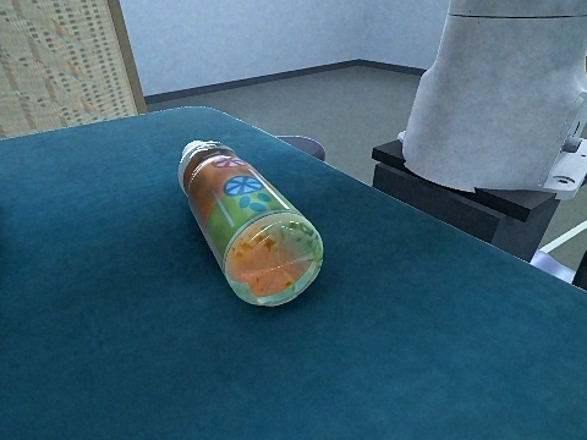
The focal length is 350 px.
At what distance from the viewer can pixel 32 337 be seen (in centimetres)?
19.8

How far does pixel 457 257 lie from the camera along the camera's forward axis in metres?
0.270

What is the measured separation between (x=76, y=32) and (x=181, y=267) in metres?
0.716

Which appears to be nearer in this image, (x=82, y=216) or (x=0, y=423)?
(x=0, y=423)

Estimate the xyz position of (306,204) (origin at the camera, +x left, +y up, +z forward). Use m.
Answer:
(-0.011, 0.014, 0.330)

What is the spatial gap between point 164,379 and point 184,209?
0.566 feet

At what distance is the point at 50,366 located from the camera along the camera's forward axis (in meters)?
0.183

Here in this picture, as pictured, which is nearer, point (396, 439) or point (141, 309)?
point (396, 439)

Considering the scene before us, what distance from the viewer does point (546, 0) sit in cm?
26.9

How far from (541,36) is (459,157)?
0.104 meters

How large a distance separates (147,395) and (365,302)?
13.6 centimetres

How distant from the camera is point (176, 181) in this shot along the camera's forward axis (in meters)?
0.368

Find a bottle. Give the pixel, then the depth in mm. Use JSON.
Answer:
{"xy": [253, 221], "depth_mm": 193}

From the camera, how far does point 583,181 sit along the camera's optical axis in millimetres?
365

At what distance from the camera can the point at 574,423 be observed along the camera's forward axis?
17.1 centimetres

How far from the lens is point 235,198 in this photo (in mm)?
216

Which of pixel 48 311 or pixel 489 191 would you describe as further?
pixel 489 191

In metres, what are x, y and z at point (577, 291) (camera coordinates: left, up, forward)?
(-0.182, -0.046, 0.243)
